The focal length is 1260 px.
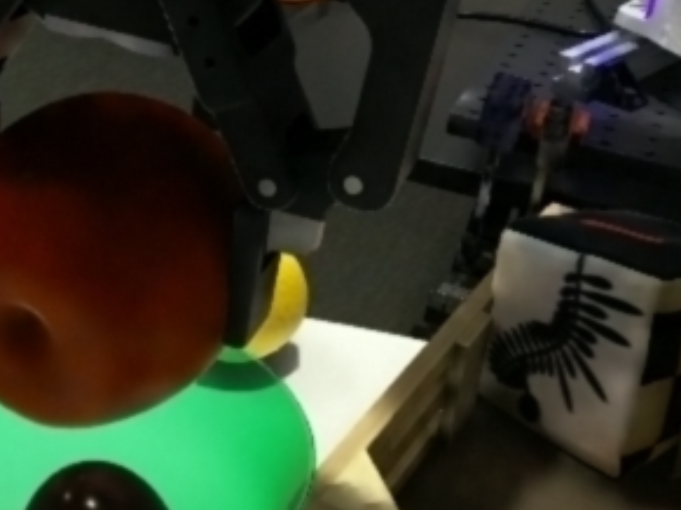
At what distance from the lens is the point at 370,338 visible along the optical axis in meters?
0.588

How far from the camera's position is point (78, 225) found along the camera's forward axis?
260 mm

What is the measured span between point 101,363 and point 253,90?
2.61 inches

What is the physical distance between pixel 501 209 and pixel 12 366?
1.659 feet

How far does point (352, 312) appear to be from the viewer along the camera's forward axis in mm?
2098

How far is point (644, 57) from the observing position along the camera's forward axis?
86.5cm

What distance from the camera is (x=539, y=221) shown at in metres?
0.518

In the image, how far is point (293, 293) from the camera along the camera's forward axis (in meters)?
0.535

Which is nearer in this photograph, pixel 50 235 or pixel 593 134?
pixel 50 235

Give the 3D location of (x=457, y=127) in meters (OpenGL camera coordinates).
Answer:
(0.068, 0.075, -0.743)

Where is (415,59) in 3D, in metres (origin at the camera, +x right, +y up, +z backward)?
(0.015, 0.038, -0.246)

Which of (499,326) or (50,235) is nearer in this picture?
(50,235)

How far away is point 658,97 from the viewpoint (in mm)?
824

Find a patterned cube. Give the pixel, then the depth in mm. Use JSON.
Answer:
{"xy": [595, 363], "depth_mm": 491}

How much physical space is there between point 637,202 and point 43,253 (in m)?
0.492

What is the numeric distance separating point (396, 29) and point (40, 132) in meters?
0.085

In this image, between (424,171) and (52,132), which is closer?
(52,132)

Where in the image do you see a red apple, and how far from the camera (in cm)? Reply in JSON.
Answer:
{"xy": [33, 272], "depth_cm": 25.9}

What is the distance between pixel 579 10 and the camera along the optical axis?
0.990 metres
